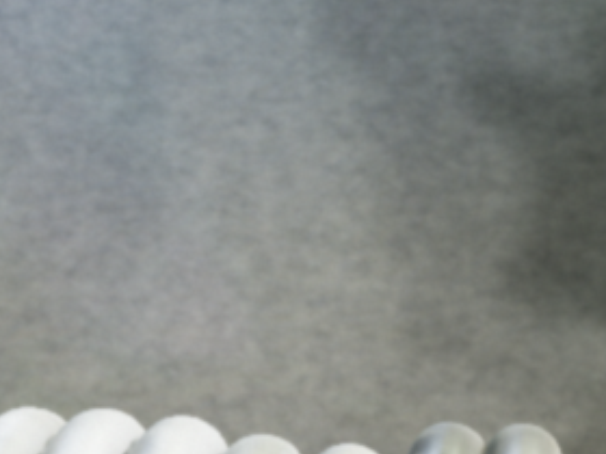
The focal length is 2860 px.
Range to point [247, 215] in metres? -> 2.01 m
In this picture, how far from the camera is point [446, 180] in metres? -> 2.03 m
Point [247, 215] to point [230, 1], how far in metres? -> 0.22 m
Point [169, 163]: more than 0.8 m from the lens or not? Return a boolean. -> True
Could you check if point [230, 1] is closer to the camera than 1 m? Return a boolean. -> False
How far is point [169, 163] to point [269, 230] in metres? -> 0.10 m
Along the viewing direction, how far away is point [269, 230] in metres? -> 2.00 m
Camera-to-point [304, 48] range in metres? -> 2.12 m
